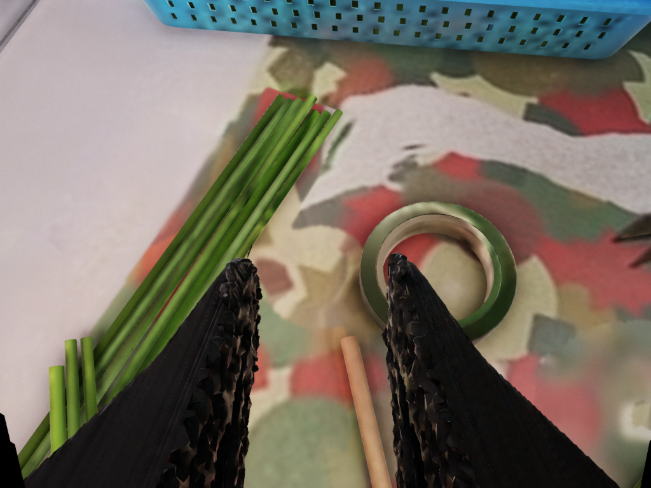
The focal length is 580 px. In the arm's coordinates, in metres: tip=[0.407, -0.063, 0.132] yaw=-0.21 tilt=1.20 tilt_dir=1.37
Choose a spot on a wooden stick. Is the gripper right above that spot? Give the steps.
Wooden stick: pixel (369, 443)
Going straight down, the gripper lands at: (332, 391)
Error right in the image ≈ 0.014 m
Error up in the image ≈ -0.021 m
Image right, in the arm's axes = (cos(yaw), sin(yaw)) = (cos(-0.21), sin(-0.21)) = (0.978, -0.208)
Image up, in the arm's axes = (-sin(yaw), cos(yaw)) = (0.208, 0.978)
Move = error right * image right + error up * image up = 0.014 * (0.978, -0.208) + (-0.021) * (0.208, 0.978) = (0.009, -0.023) m
Goal = tip + move = (0.407, -0.063) + (0.009, -0.023) = (0.416, -0.086) m
Distance to move = sqrt(0.009^2 + (-0.023)^2) = 0.025 m
Lined up (within 0.02 m)? 0.025 >= 0.02, so no
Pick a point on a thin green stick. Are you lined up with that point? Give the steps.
Thin green stick: pixel (87, 354)
Going straight down, the gripper lands at: (332, 391)
Error right in the image ≈ -0.095 m
Error up in the image ≈ 0.013 m
Image right, in the arm's axes = (cos(yaw), sin(yaw)) = (cos(-0.21), sin(-0.21)) = (0.978, -0.208)
Image up, in the arm's axes = (-sin(yaw), cos(yaw)) = (0.208, 0.978)
Move = error right * image right + error up * image up = -0.095 * (0.978, -0.208) + 0.013 * (0.208, 0.978) = (-0.090, 0.032) m
Goal = tip + move = (0.407, -0.063) + (-0.090, 0.032) = (0.317, -0.031) m
Distance to move = sqrt((-0.090)^2 + 0.032^2) = 0.096 m
Lined up (within 0.02 m)? 0.096 >= 0.02, so no
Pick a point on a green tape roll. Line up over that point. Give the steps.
Green tape roll: pixel (376, 285)
Going straight down, the gripper lands at: (332, 391)
Error right in the image ≈ 0.017 m
Error up in the image ≈ 0.038 m
Image right, in the arm's axes = (cos(yaw), sin(yaw)) = (cos(-0.21), sin(-0.21)) = (0.978, -0.208)
Image up, in the arm's axes = (-sin(yaw), cos(yaw)) = (0.208, 0.978)
Move = error right * image right + error up * image up = 0.017 * (0.978, -0.208) + 0.038 * (0.208, 0.978) = (0.025, 0.034) m
Goal = tip + move = (0.407, -0.063) + (0.025, 0.034) = (0.432, -0.029) m
Distance to move = sqrt(0.025^2 + 0.034^2) = 0.042 m
Lined up before the move (within 0.02 m)? 0.042 >= 0.02, so no
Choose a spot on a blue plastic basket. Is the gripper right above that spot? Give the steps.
Blue plastic basket: pixel (632, 12)
Going straight down, the gripper lands at: (332, 391)
Error right in the image ≈ 0.119 m
Error up in the image ≈ 0.134 m
Image right, in the arm's axes = (cos(yaw), sin(yaw)) = (cos(-0.21), sin(-0.21)) = (0.978, -0.208)
Image up, in the arm's axes = (-sin(yaw), cos(yaw)) = (0.208, 0.978)
Move = error right * image right + error up * image up = 0.119 * (0.978, -0.208) + 0.134 * (0.208, 0.978) = (0.144, 0.106) m
Goal = tip + move = (0.407, -0.063) + (0.144, 0.106) = (0.551, 0.043) m
Distance to move = sqrt(0.144^2 + 0.106^2) = 0.179 m
Lined up (within 0.02 m)? 0.179 >= 0.02, so no
